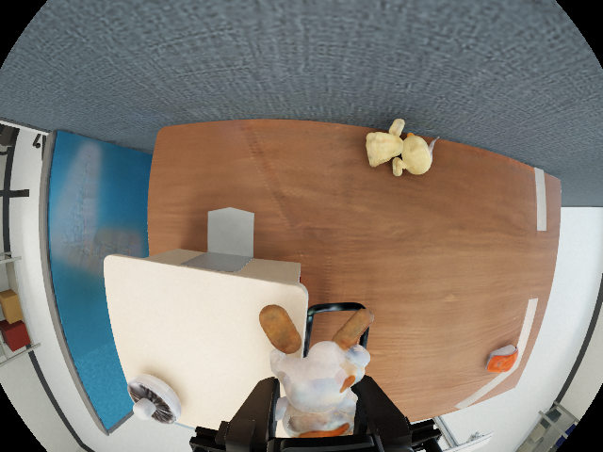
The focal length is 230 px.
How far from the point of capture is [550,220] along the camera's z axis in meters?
0.216

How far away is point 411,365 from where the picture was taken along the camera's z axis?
0.231m

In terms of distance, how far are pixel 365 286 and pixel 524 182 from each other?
27.1cm

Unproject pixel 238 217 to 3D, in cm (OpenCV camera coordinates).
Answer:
(-6.2, -0.9, 22.5)

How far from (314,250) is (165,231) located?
16.3 centimetres

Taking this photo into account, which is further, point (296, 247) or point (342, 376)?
point (296, 247)

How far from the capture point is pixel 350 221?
22.3cm

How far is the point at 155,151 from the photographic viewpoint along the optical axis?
8.80 inches

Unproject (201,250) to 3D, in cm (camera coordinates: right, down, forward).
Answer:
(-10.5, 2.6, 22.8)

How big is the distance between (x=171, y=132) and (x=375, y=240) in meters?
0.251

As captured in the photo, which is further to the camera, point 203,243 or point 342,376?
point 203,243

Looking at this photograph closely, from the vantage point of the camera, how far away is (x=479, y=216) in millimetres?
220

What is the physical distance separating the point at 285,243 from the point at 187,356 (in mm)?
136

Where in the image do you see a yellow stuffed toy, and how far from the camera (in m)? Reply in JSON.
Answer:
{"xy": [391, 146], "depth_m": 0.195}

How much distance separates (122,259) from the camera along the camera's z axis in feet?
0.414

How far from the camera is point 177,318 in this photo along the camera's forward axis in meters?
0.128

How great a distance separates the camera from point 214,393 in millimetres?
130

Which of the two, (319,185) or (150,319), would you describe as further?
(319,185)

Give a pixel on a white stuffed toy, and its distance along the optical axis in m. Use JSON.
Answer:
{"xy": [317, 379], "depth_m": 0.081}
